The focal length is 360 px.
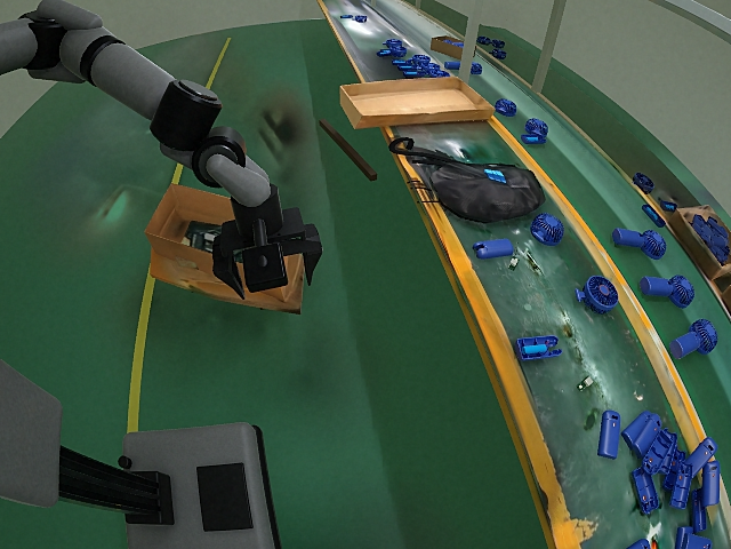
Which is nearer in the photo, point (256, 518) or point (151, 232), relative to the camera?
point (256, 518)

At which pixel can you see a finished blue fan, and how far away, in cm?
(679,292), 66.6 cm

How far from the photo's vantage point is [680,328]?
0.623 metres

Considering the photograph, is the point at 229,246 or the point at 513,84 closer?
the point at 229,246

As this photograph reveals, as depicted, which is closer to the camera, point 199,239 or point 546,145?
point 546,145

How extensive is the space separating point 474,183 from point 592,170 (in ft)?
1.720

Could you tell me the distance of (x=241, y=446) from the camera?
0.947 metres

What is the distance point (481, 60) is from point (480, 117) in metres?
0.777

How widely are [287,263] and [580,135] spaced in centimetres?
123.0

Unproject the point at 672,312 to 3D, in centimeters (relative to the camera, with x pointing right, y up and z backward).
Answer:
(73.8, -9.2, -65.2)

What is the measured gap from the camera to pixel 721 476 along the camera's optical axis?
1.291ft

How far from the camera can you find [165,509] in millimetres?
750

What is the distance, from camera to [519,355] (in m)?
0.611

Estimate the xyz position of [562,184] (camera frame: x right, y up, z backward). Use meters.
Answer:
(0.577, 0.263, -0.934)

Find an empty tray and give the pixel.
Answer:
(414,105)

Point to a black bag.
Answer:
[463,196]

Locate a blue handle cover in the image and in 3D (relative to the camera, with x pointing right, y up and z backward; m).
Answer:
[649, 434], at (0.527, -0.296, -0.483)

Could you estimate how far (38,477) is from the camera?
27.5 centimetres

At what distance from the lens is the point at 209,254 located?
1144 millimetres

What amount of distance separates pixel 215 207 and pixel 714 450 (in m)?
1.749

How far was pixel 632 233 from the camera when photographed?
753mm
